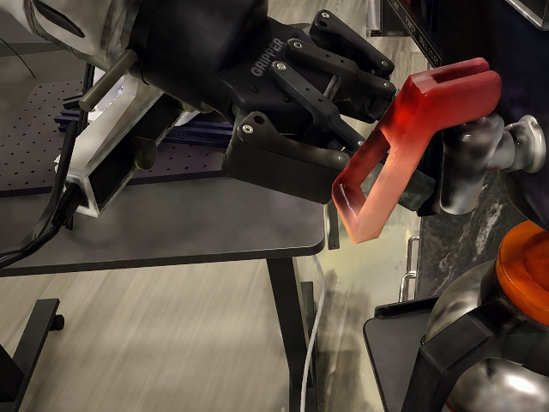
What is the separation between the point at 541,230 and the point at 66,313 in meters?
1.655

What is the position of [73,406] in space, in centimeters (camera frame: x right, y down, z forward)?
(-55.0, 54.8, 151.3)

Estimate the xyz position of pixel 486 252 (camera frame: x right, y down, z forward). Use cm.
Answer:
(23.5, 5.2, 61.3)

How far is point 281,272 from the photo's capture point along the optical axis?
108.5 cm

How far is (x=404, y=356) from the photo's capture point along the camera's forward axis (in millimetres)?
513

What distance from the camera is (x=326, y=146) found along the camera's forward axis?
0.299 metres

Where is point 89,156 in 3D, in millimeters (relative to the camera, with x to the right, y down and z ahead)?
(-102, -27, 306)

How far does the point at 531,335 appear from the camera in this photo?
1.104 feet

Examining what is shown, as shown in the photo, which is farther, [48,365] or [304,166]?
[48,365]

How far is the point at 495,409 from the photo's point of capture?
14.32 inches

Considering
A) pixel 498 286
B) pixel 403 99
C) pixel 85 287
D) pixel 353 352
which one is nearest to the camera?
pixel 403 99

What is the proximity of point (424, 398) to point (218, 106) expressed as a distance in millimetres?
221

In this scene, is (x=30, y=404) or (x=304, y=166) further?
(x=30, y=404)

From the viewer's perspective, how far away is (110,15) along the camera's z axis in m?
0.266

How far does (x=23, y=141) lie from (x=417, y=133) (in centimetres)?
81.9

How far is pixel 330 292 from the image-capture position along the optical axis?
1.688m

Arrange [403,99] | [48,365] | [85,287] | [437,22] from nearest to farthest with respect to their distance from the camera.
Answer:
[403,99]
[437,22]
[48,365]
[85,287]

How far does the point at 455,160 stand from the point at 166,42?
160 millimetres

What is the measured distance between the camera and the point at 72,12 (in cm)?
22.9

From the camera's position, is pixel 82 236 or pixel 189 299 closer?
pixel 82 236

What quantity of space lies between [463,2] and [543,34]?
62 millimetres

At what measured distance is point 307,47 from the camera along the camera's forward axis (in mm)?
304

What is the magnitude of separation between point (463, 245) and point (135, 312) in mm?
1309
